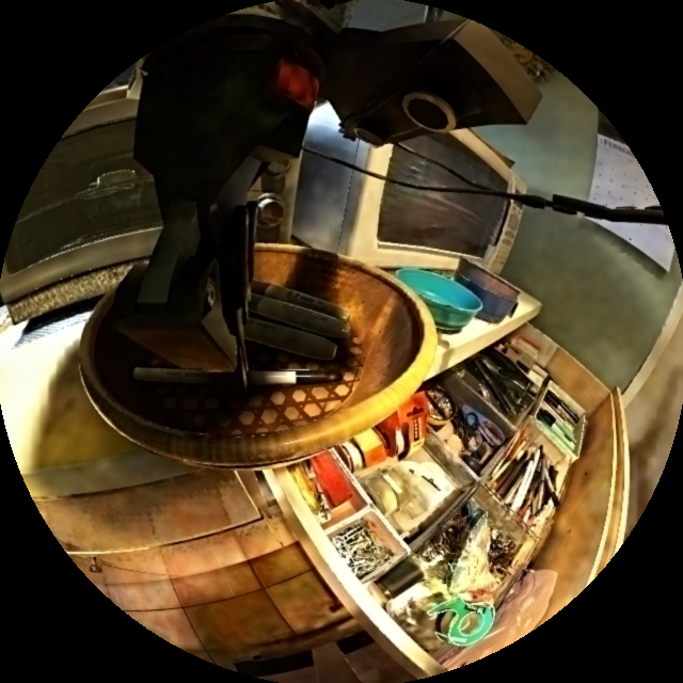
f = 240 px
<question>What is the depth separation between the surface at x=380, y=244 and the surface at x=557, y=380, the farther of the two?
A. 17.8 cm B. 29.9 cm C. 50.2 cm</question>
<answer>A.</answer>
<question>How long would a straight line from the surface at x=419, y=205 to the white pen at x=312, y=378 be?
A. 58.5 cm B. 30.3 cm</question>
<answer>B.</answer>
<question>distance from camera to the white pen at x=312, y=378?
A. 4.3 cm B. 15.0 cm C. 8.0 cm D. 28.2 cm</question>
<answer>B.</answer>
<question>Report the point-to-point distance between the surface at x=380, y=244 and the surface at x=487, y=231.
A. 30.4 cm B. 43.0 cm</question>
<answer>A.</answer>
<question>How far back from the lens is the surface at x=419, y=205?
A. 15.5 cm B. 30.2 cm C. 8.0 cm</question>
<answer>B.</answer>
